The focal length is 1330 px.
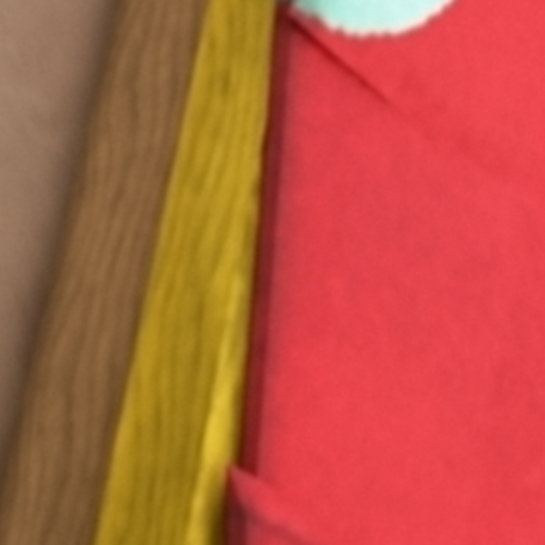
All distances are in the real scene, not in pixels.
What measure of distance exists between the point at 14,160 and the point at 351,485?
4.44 inches

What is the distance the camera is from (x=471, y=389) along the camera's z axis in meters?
0.202

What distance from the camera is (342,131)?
19.5 centimetres

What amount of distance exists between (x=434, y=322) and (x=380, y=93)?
0.035m

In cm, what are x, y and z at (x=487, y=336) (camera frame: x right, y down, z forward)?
(3.4, 1.0, 20.8)

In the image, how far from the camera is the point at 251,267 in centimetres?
18.2

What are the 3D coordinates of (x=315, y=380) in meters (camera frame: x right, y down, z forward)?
(0.006, 0.015, 0.180)

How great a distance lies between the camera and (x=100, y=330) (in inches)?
9.40

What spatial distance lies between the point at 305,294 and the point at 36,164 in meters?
0.099

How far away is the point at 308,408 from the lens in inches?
6.99

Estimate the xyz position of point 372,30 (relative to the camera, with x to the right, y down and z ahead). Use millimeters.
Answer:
(15, -36, 199)

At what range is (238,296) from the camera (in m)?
0.179

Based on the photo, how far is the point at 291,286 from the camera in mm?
180

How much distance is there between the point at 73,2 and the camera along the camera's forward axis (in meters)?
0.279

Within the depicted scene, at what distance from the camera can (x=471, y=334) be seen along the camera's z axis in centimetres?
20.5
